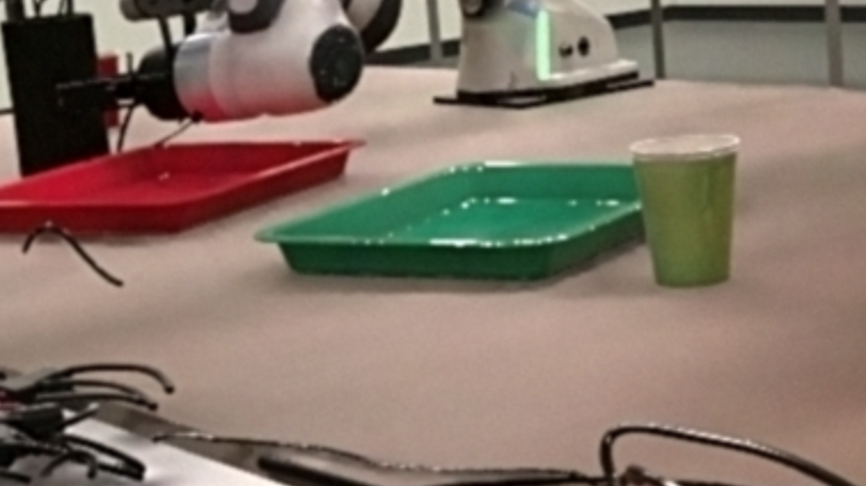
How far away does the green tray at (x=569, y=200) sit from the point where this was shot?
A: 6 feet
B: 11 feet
A: 6 feet
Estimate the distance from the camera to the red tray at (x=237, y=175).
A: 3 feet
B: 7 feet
B: 7 feet
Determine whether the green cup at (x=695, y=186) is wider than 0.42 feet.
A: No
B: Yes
A: No
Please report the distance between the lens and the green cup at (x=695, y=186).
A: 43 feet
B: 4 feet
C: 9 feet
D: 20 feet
B: 4 feet
